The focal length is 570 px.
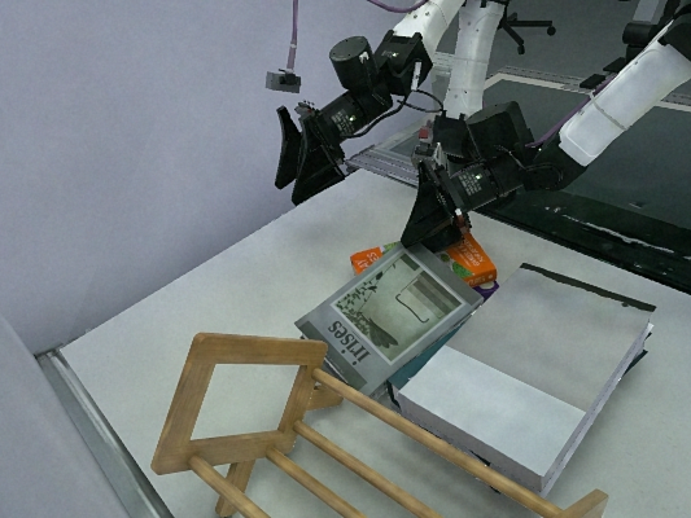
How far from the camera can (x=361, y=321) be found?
0.783 m

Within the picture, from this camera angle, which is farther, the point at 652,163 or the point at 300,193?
the point at 652,163

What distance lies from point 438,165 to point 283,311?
0.342 metres

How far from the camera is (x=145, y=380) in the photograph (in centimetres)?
87.0

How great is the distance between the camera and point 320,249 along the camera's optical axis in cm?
105.8

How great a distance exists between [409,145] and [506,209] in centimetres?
35.9

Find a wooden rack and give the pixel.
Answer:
[210, 452]

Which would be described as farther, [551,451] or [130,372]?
[130,372]

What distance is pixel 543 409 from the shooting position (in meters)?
0.579

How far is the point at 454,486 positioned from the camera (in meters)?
0.650

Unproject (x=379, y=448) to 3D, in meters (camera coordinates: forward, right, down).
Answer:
(0.705, 0.041, 0.233)

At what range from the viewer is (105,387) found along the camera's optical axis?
872 millimetres

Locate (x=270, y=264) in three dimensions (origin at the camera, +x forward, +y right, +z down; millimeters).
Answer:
(1048, -137, 11)

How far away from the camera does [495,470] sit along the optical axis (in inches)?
22.71

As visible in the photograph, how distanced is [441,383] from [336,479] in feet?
0.589

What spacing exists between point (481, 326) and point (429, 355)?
73 millimetres

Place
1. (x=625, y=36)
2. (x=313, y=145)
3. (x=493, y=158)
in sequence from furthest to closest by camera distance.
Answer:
1. (x=625, y=36)
2. (x=493, y=158)
3. (x=313, y=145)

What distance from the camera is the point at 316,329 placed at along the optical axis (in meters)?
0.782
